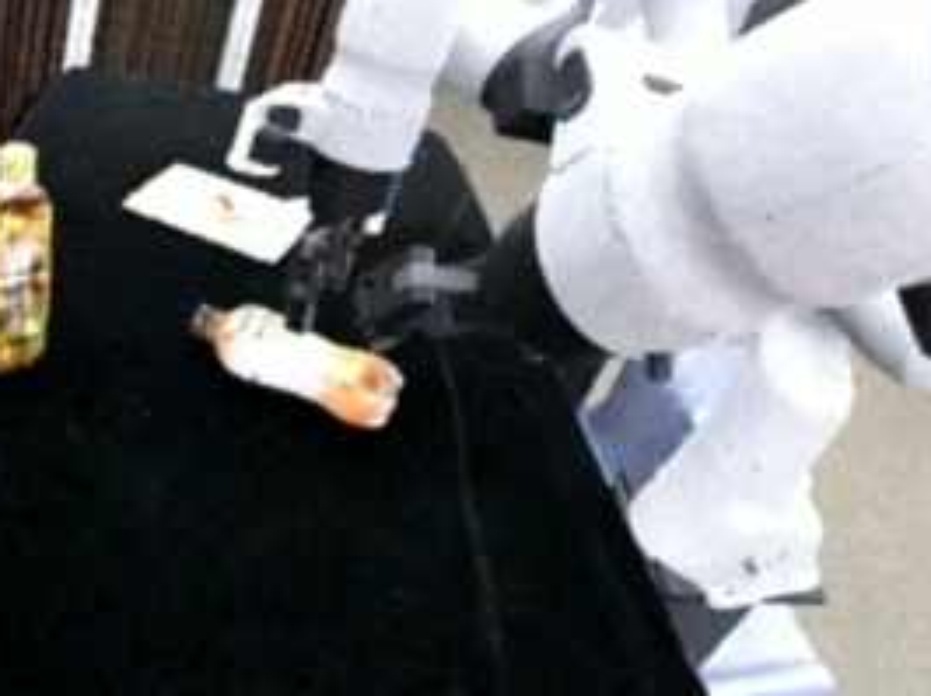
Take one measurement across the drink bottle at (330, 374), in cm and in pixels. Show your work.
Real size ≈ 19.3 cm
Edges: (210, 325), (395, 402)
Size in pixels = √((395 - 210)² + (402 - 325)²) = 200 px
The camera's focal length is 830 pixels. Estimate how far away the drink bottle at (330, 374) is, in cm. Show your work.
Distance from the camera = focal length × real size / size in pixels = 830 × 19.3 / 200 = 80.1 cm
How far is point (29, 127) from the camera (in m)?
0.997
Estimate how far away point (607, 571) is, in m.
0.740
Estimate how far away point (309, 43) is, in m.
1.745
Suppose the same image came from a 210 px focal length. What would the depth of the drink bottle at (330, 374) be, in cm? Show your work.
Distance from the camera = focal length × real size / size in pixels = 210 × 19.3 / 200 = 20.3 cm
